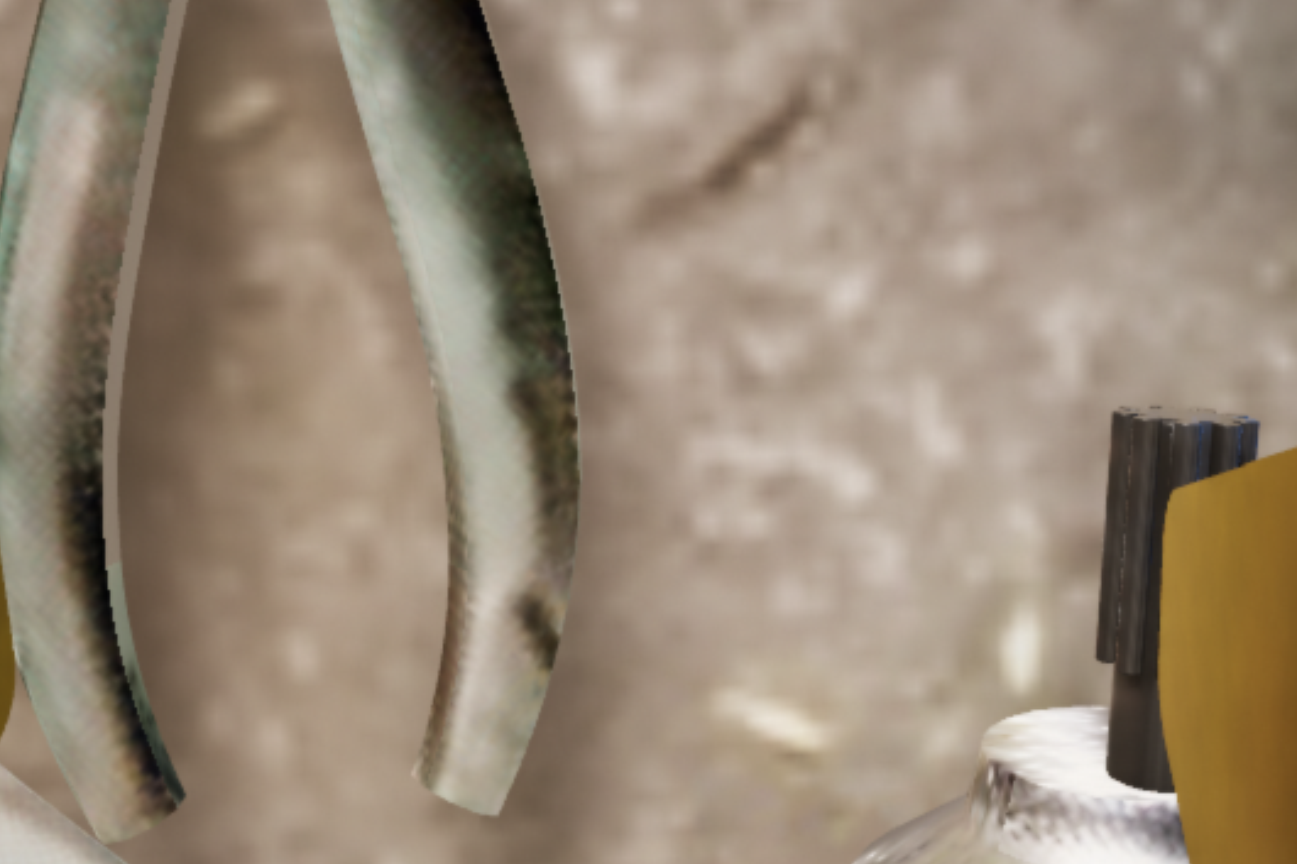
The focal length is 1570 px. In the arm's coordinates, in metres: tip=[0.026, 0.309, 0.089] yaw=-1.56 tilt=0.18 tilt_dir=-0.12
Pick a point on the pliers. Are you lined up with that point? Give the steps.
Pliers: pixel (47, 468)
Spot straight below the gripper: (669, 454)
Offset right in the image ~ -0.051 m
Offset up in the image ~ 0.002 m
Image right, in the arm's axes = (cos(yaw), sin(yaw)) = (cos(-1.56), sin(-1.56)) = (0.011, -1.000)
Image up, in the arm's axes = (-sin(yaw), cos(yaw)) = (1.000, 0.011)
Move = offset right * image right + offset up * image up = -0.051 * (0.011, -1.000) + 0.002 * (1.000, 0.011) = (0.001, 0.051) m
New position = tip + move = (0.026, 0.309) + (0.001, 0.051) = (0.027, 0.360) m
Distance to move = sqrt(0.001**2 + 0.051**2) = 0.051 m
Lined up (within 0.02 m)? 0.051 >= 0.02, so no
